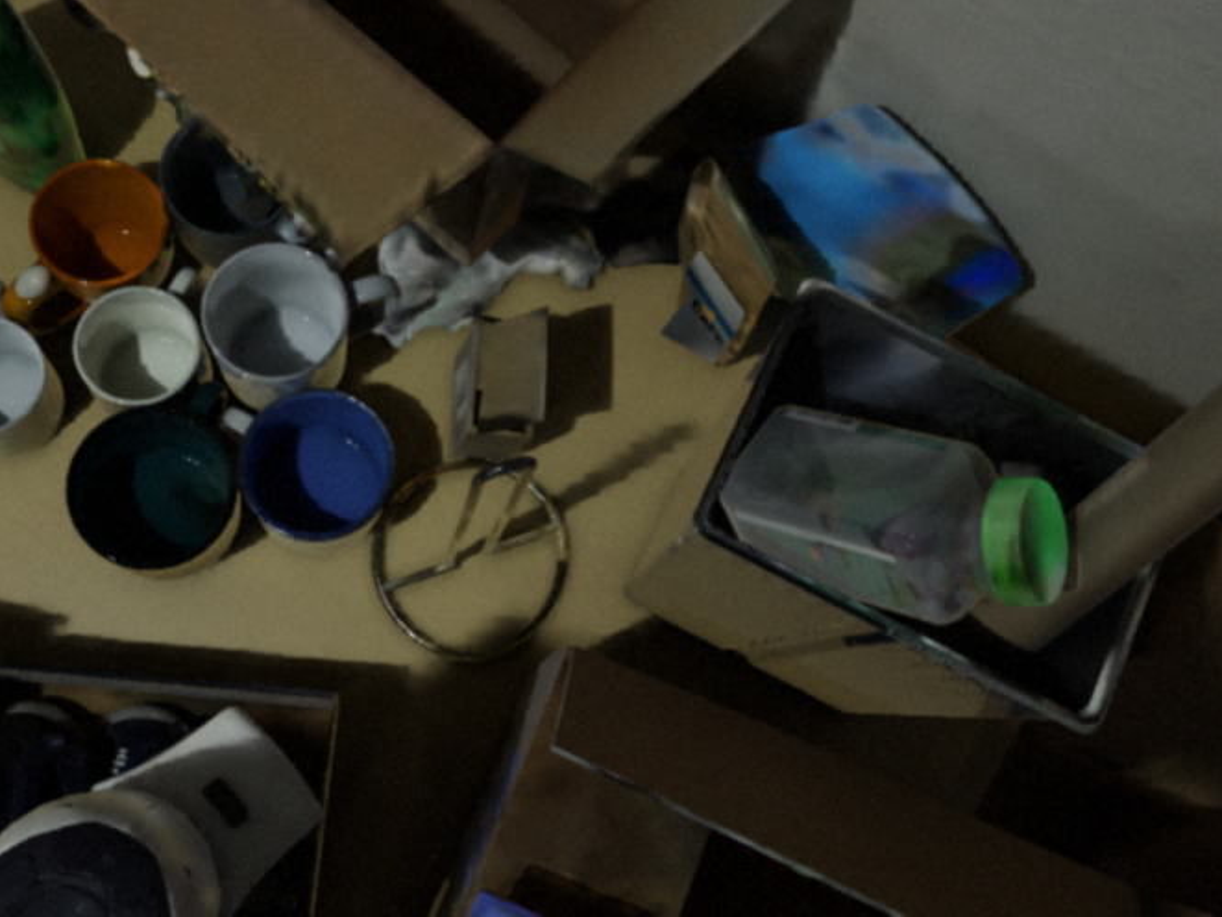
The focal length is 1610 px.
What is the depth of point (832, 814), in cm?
78.5
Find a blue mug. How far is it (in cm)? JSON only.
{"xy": [318, 479], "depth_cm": 110.0}
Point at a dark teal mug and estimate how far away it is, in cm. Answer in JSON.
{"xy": [135, 474], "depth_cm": 108.3}
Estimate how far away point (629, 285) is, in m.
1.172
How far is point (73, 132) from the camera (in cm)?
104.7
